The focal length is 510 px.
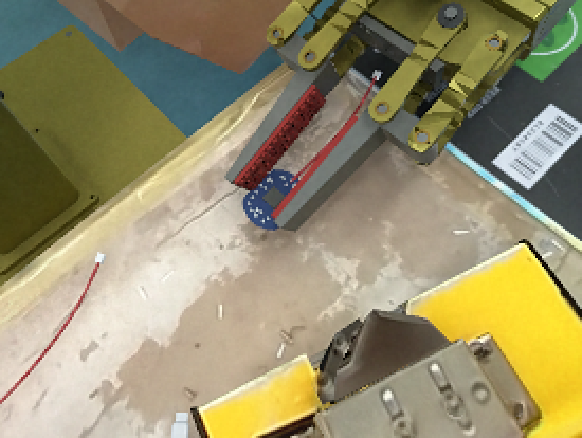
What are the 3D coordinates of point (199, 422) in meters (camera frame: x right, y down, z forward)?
(-0.028, 0.060, 0.156)

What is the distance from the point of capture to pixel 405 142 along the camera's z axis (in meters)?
0.21

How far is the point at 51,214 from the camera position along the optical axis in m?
0.72

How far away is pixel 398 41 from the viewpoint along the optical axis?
213 millimetres

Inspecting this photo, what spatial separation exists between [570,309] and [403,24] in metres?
0.12

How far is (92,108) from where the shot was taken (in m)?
0.82

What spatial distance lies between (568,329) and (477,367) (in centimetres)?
4.6

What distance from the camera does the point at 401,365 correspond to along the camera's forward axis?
5.71 inches

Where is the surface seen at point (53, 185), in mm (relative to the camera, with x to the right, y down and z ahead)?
(-323, -47, 677)

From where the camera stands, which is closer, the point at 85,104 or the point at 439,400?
the point at 439,400

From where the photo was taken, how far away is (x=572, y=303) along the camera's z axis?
0.556 ft

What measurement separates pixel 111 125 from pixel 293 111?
658 mm

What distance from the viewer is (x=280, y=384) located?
0.527 ft

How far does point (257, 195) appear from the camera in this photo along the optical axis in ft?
0.81

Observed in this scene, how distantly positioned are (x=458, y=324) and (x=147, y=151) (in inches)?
27.30

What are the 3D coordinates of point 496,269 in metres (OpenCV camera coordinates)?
(0.066, 0.016, 0.174)

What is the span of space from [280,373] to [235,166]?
10.0 centimetres

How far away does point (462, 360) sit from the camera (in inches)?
5.53

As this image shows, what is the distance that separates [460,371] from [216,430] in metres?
0.07
